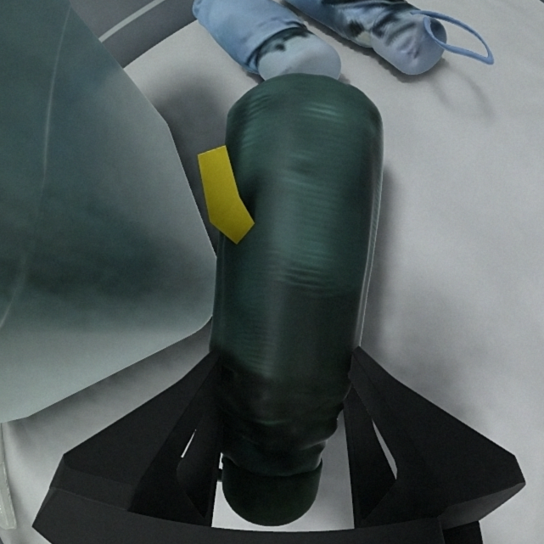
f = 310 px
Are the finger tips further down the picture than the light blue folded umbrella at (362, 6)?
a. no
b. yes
b.
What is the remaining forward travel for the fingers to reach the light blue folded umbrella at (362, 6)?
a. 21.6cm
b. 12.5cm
b.
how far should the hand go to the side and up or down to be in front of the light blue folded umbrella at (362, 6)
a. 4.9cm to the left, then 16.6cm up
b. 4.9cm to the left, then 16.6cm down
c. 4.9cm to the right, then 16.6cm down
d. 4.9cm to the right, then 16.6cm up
d.
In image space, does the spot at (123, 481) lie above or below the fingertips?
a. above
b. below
b.
